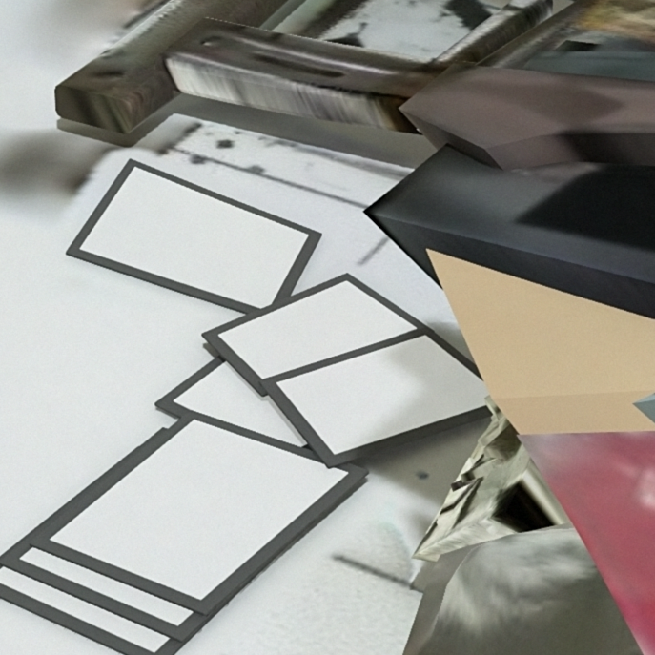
Query: From the camera's point of view, is the white panel near (162, 536) more than 0.65 metres away? Yes or no?
Result: yes
Query: Find the depth of the mauve brown angular block near (616, 110). In m, please.
Result: about 0.95 metres
Query: What's the range from the camera to the spot at (266, 260)? In m, please.
Result: about 1.28 metres
Query: Of the spot at (297, 249) and the spot at (119, 492), which is a longer way from the camera?
Result: the spot at (297, 249)
